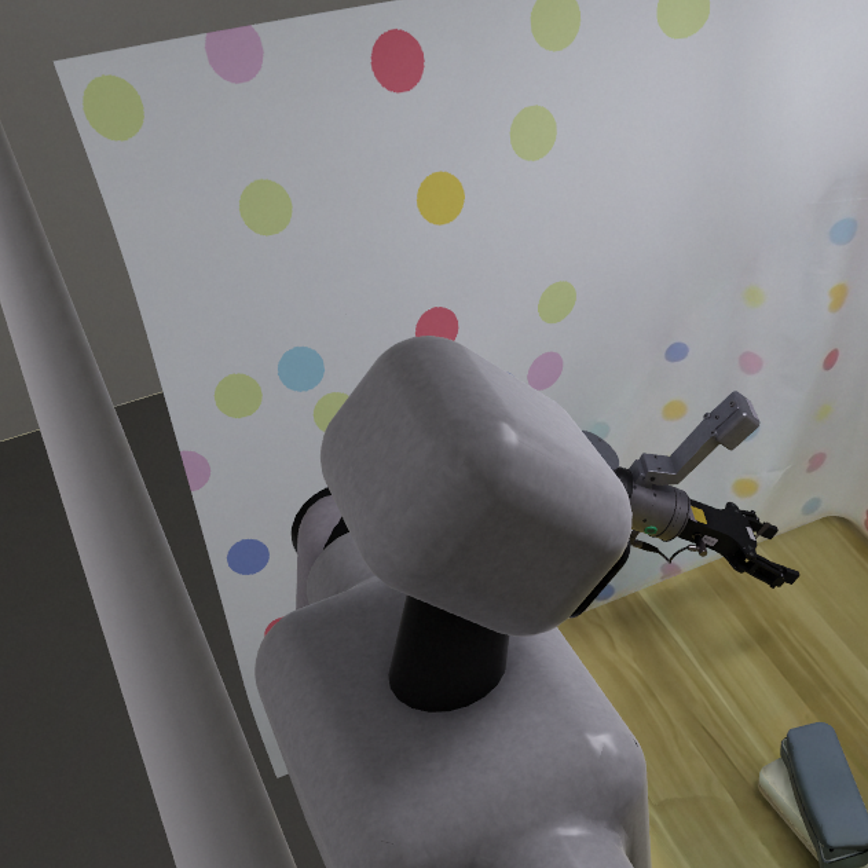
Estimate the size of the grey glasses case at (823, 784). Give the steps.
Real span ≈ 16.0 cm
Edge pixels: (802, 726), (854, 867)
Apparent span = √((854 - 802)² + (867 - 726)²) = 150 px
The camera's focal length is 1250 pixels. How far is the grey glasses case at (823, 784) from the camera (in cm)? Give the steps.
Distance = focal length · real span / apparent span = 1250 · 16.0 / 150 = 133.3 cm
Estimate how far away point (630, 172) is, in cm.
119.4
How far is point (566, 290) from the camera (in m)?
1.270
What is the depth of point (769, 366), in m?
1.429
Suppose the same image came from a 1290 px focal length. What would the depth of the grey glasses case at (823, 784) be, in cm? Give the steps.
Distance = focal length · real span / apparent span = 1290 · 16.0 / 150 = 137.6 cm
